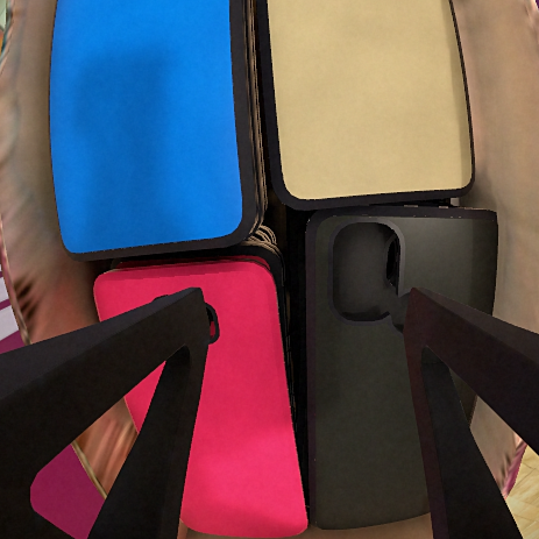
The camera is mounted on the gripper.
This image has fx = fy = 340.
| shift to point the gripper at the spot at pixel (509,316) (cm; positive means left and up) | [-7.3, -2.0] |
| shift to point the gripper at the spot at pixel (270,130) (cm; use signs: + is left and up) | [1.2, 3.7] |
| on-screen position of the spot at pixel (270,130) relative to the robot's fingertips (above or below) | above |
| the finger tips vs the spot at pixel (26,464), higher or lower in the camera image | higher |
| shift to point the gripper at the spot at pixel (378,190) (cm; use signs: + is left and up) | [-2.3, 1.8] |
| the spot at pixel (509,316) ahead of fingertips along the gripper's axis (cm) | 2.1 |
